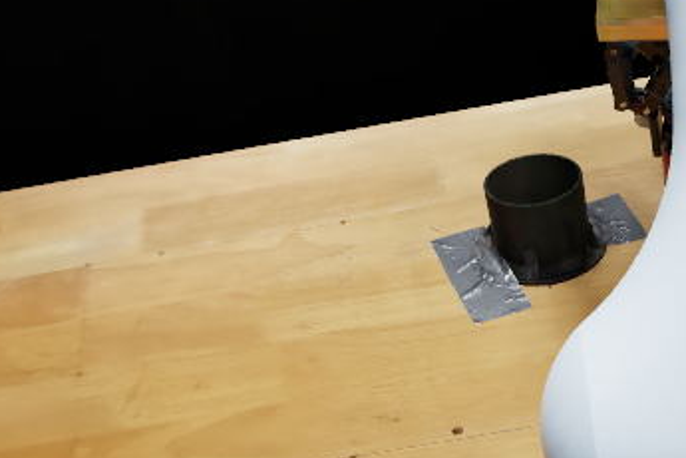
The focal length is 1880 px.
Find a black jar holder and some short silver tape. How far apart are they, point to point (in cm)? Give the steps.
Black jar holder: pixel (521, 198), depth ≈ 155.7 cm
Short silver tape: pixel (605, 214), depth ≈ 156.8 cm
Difference in the image plane ≈ 7.2 cm
Depth difference = 156.8 − 155.7 = 1.1 cm
Total distance = √(difference in the image plane² + depth difference²) = √(7.2² + 1.1²) = 7.3 cm
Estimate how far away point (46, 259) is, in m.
1.64
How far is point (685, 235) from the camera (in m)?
0.75
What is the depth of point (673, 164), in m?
0.78
